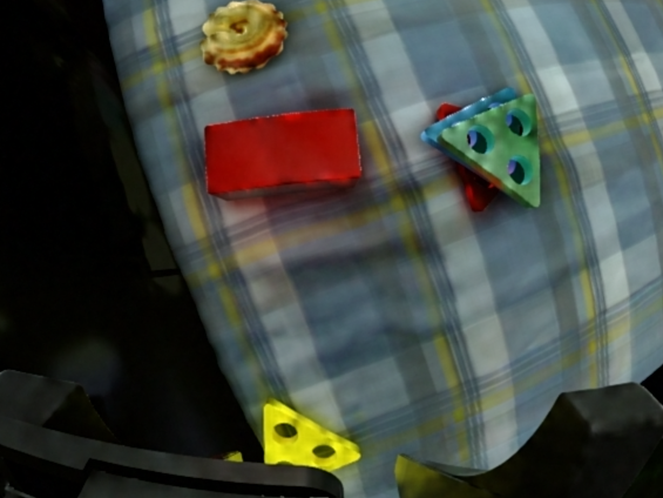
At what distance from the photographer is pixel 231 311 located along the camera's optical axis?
0.555ft

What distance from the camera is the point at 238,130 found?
0.142 meters

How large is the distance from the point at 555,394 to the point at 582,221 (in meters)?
0.095

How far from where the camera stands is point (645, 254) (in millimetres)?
173

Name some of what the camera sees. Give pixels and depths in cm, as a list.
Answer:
- red rectangular block (231, 156): 14.2 cm
- red triangle block (481, 197): 16.3 cm
- round baked good (258, 28): 15.9 cm
- green triangle block (496, 148): 14.7 cm
- yellow triangle block (283, 450): 16.3 cm

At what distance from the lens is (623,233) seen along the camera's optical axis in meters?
0.173

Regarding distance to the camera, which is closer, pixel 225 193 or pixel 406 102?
pixel 225 193

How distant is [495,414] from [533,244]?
8.9cm

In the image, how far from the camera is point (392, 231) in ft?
0.560

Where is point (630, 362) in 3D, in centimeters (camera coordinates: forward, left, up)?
(17.3, -18.0, -6.5)

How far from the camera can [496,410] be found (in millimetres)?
173

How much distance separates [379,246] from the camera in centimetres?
17.1

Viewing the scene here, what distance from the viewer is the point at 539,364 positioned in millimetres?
173

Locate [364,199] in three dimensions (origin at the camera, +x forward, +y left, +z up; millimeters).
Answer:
(169, -15, 22)

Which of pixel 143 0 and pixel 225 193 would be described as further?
pixel 143 0

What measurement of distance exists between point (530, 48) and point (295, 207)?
0.155 metres

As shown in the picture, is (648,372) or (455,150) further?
(648,372)

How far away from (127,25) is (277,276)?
0.166m
